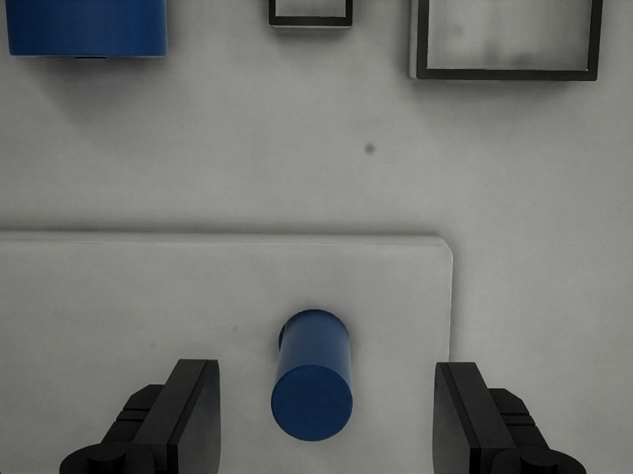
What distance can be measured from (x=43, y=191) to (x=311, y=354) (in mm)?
84

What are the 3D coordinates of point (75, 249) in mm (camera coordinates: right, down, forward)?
(-56, 3, 194)

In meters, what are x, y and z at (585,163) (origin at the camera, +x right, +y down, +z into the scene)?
(0.065, -0.018, 0.201)

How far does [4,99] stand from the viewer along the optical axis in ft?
0.661

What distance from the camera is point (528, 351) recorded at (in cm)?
21.1

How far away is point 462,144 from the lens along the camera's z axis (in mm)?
201

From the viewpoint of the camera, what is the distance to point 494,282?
0.208 metres

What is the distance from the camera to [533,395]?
0.214 metres

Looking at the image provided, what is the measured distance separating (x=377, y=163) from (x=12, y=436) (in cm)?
11.1

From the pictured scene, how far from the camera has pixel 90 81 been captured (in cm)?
20.0

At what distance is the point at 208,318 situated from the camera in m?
0.197

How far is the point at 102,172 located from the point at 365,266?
0.224 ft

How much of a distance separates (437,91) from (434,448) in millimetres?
87

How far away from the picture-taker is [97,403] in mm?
202
